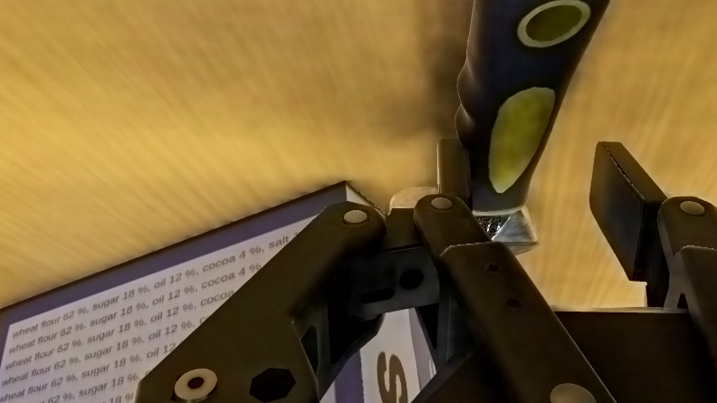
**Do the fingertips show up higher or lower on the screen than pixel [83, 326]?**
Higher

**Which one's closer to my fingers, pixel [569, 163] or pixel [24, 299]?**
Pixel [569, 163]

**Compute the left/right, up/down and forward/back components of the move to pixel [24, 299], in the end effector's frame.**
Left by 19.2 centimetres / down by 7.9 centimetres / forward by 3.3 centimetres

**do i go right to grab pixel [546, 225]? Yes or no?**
Yes

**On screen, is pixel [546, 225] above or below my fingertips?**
Below

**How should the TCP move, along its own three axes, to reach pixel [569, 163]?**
Right by 2.3 centimetres / down by 1.5 centimetres / forward by 3.5 centimetres

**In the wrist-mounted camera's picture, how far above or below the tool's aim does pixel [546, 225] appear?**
Down by 5.9 centimetres

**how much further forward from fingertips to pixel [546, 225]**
6.5 centimetres

